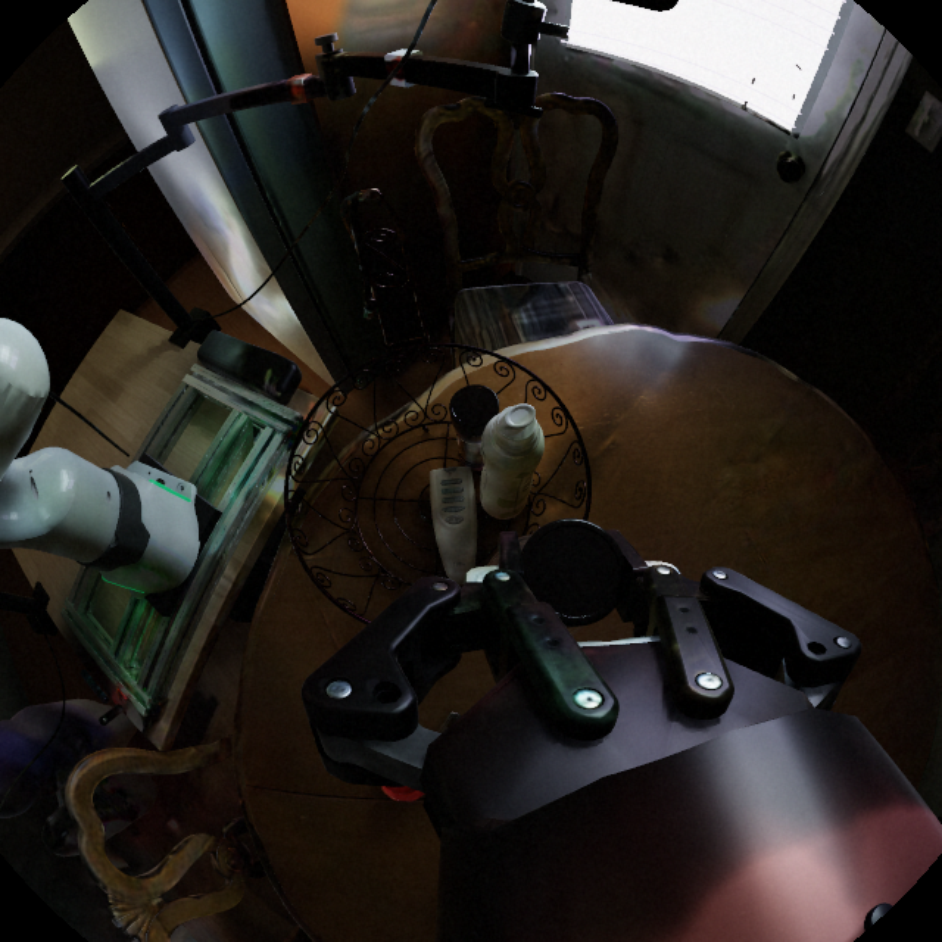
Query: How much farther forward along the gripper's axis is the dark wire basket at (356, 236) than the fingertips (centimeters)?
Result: Around 2.6cm
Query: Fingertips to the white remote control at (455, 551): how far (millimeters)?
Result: Around 285mm
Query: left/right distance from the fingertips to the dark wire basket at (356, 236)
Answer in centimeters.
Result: Left 8.8cm
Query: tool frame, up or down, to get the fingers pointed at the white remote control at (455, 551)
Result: Down
